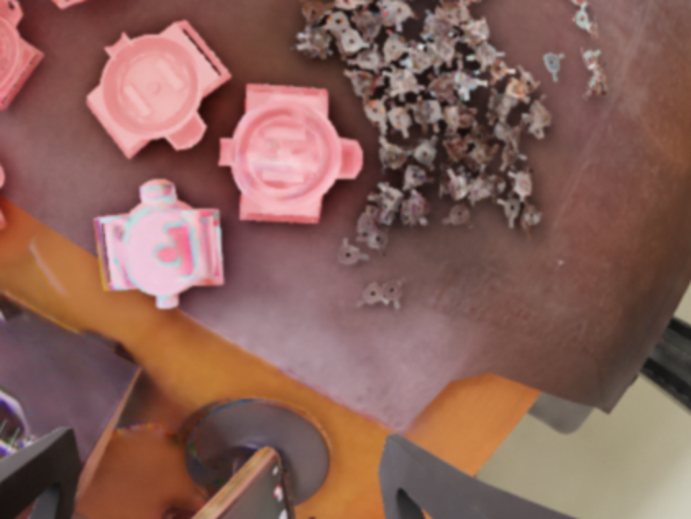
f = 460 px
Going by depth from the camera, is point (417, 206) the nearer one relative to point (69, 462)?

Nope.

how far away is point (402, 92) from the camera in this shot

19.3 cm.

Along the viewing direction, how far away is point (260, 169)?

19.1 cm.

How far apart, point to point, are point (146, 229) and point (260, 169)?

5.5 cm.

